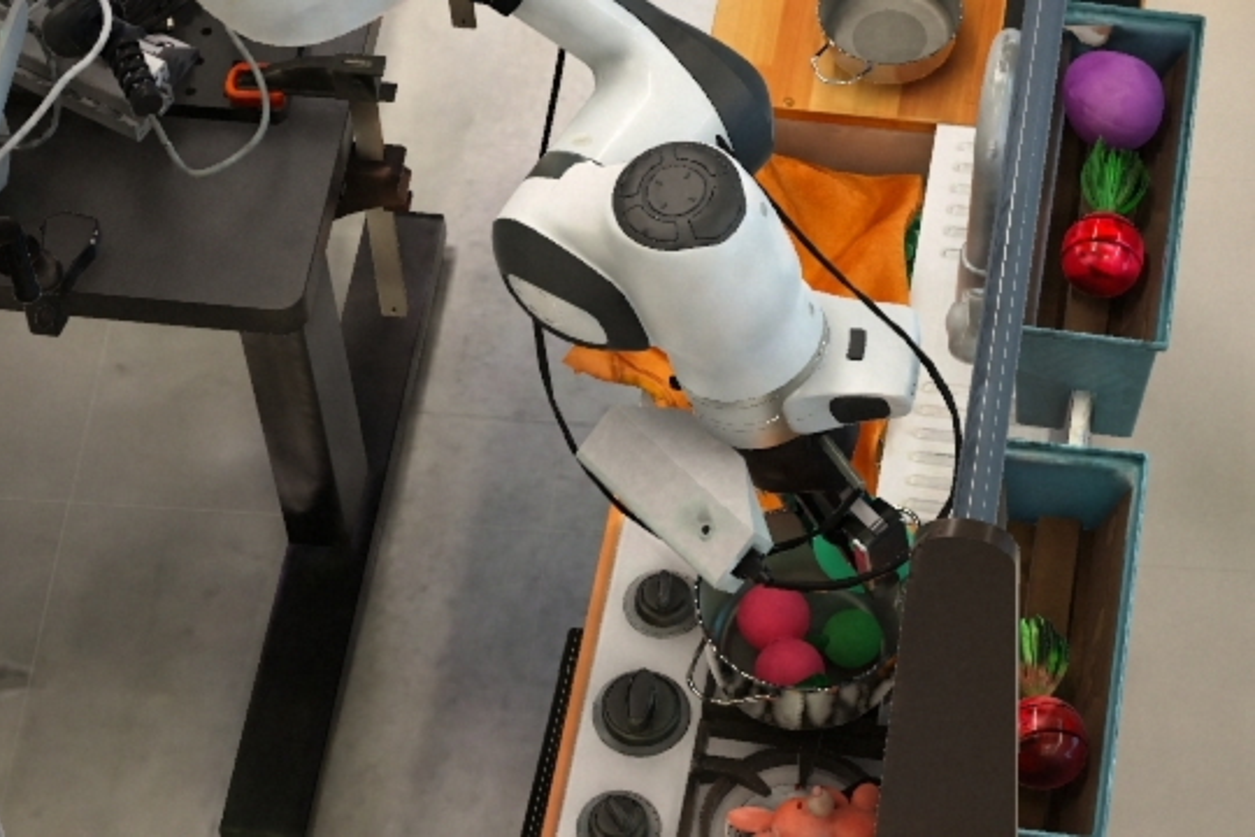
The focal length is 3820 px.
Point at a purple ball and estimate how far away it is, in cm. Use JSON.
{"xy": [1116, 82], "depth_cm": 237.5}
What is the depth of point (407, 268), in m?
3.221
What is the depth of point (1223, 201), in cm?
325.3
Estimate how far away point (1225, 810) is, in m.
2.915
